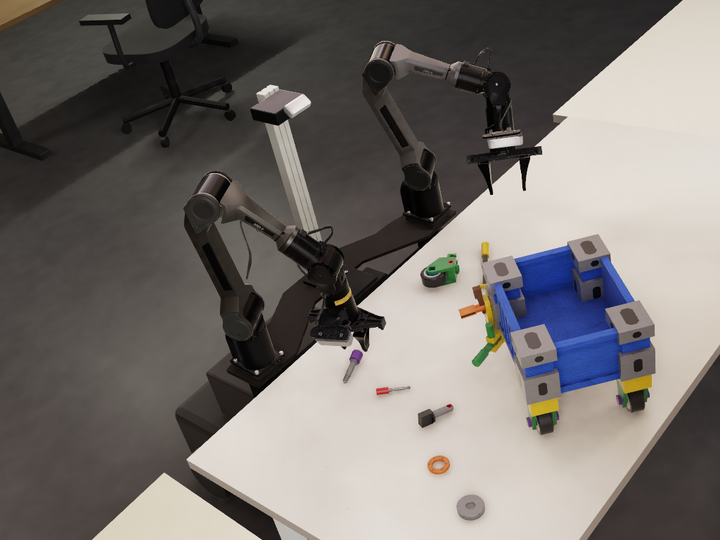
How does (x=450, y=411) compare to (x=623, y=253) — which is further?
(x=623, y=253)

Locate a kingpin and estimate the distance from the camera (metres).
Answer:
(422,416), 1.721 metres

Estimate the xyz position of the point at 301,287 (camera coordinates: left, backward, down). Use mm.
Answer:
(137, -2164, 40)

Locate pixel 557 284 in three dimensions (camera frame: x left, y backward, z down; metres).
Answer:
(-0.376, -1.769, 0.027)

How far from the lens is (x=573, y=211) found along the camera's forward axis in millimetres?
2197

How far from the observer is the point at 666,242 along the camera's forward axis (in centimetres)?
203.0

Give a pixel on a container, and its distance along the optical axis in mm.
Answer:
(587, 315), 1705 mm

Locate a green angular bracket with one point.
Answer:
(439, 265)

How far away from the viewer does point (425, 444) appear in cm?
170.4

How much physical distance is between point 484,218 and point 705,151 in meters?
0.573

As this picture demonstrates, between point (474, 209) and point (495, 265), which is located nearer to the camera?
point (495, 265)

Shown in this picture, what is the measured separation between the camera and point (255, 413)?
186.8 centimetres

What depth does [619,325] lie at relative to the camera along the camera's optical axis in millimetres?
1528

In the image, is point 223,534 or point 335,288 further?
point 335,288

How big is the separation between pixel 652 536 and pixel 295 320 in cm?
106.3

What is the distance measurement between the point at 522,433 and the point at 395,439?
0.235 m

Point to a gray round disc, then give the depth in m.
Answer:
[466,512], 1.547 m

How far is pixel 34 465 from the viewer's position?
118.29 inches

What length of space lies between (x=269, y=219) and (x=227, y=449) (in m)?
0.458

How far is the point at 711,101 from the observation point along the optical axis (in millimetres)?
2474

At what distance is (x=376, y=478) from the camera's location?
1.663 metres
